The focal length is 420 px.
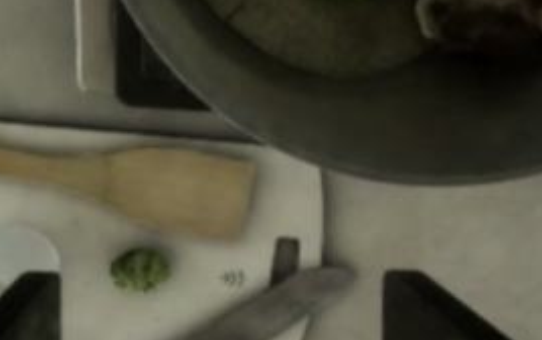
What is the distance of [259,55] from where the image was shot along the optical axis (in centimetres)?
20.7

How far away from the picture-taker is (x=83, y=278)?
1.006 feet

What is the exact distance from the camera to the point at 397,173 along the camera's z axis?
13.2 centimetres

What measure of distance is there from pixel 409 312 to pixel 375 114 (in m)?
0.11

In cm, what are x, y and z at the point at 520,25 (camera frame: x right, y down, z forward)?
(8.6, -5.5, 16.7)

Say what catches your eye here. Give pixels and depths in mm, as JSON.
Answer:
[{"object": "wooden spatula", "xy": [207, 205], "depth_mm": 288}, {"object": "small broccoli floret", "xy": [148, 266], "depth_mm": 291}, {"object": "flat round food", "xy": [306, 21], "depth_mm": 203}]

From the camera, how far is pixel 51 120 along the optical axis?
26.1cm

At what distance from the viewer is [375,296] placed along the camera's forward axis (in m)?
0.36

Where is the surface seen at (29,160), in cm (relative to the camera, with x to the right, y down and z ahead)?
(-16.3, -0.6, 25.5)

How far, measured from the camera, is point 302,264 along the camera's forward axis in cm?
32.8

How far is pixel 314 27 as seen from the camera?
20.5 centimetres

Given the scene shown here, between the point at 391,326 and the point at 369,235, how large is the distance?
0.25 meters

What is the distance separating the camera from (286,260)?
336mm
